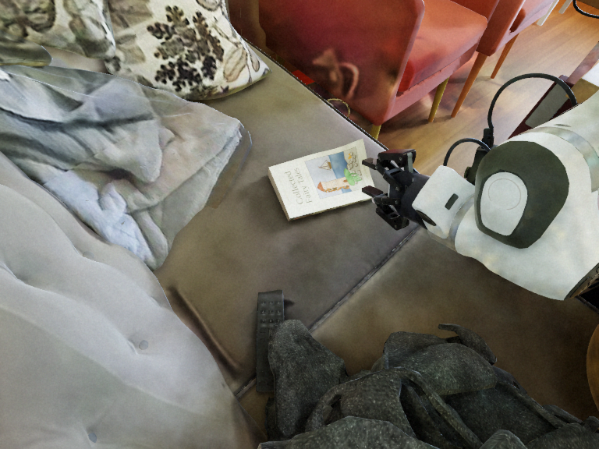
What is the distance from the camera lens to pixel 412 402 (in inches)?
11.16

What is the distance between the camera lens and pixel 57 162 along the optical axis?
0.49 m

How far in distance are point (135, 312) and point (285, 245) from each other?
0.27m

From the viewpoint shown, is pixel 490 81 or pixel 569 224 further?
pixel 490 81

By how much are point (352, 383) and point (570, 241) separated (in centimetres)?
24.9

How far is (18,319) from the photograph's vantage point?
231 mm

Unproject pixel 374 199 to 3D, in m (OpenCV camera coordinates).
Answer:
(0.135, -0.044, 0.573)

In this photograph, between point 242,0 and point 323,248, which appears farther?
point 242,0

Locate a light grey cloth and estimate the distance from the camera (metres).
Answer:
(157,142), 0.600 metres

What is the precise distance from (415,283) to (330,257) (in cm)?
15.8

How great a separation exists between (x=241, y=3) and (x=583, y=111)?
1339 mm

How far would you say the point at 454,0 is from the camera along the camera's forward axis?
1.24 m

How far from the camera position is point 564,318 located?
54.7cm

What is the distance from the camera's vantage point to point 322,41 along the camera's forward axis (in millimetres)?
998

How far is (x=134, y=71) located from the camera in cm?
67.7

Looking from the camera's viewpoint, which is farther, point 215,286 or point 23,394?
point 215,286

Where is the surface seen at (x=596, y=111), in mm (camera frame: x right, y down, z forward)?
(305, -117, 329)

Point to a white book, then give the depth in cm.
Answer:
[293, 182], 63.7 cm

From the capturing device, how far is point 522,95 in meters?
1.86
